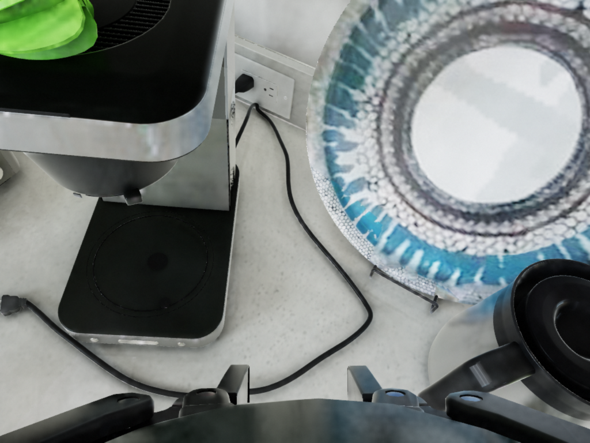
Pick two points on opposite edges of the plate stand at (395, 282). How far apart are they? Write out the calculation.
Actual span ≈ 9.0 cm
Edge pixels: (372, 268), (438, 307)
Span in pixels = sqrt((438 - 372)^2 + (307 - 268)^2) = 77 px
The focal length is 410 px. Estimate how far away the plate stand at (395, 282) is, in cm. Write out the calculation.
Distance from the camera = focal length * actual span / span in pixels = 410 * 9.0 / 77 = 47.9 cm
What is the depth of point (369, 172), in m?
0.524
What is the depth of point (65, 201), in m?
0.560
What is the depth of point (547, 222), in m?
0.469
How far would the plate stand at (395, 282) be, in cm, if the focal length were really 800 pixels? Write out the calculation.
Distance from the camera = focal length * actual span / span in pixels = 800 * 9.0 / 77 = 93.5 cm
